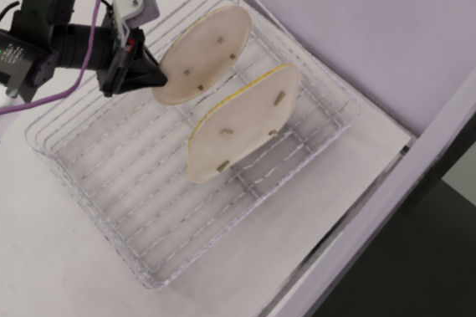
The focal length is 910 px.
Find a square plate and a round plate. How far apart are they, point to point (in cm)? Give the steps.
Square plate: pixel (255, 104), depth ≈ 126.2 cm
Round plate: pixel (197, 74), depth ≈ 126.8 cm
Gap in the image plane ≈ 9.1 cm
Depth gap = 126.8 - 126.2 = 0.6 cm
Distance = √(gap in the image plane² + depth gap²) = √(9.1² + 0.6²) = 9.1 cm
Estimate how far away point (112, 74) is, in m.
1.15
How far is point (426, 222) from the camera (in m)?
2.15
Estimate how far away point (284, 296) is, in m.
1.37
